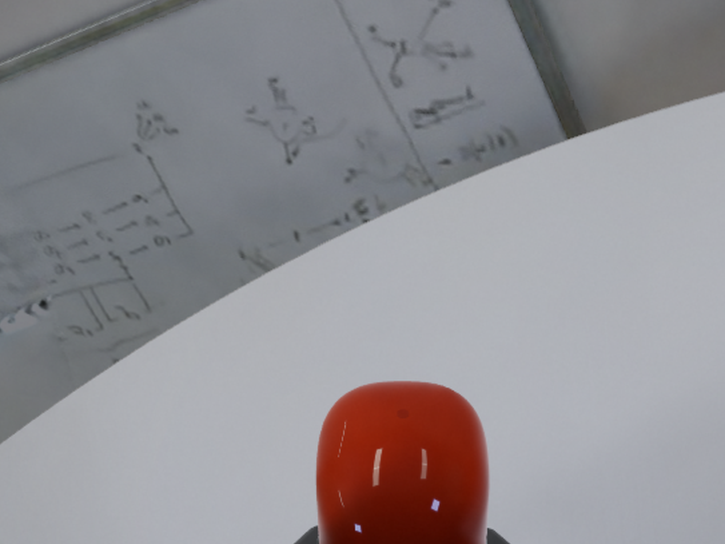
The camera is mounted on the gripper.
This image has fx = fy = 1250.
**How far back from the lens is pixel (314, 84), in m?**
Approximately 1.25 metres.

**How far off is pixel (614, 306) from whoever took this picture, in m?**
Approximately 0.40 metres.

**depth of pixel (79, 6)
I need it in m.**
Approximately 1.25 metres.

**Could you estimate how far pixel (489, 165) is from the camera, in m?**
Approximately 1.28 metres.

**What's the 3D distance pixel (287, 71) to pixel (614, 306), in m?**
Approximately 0.89 metres.

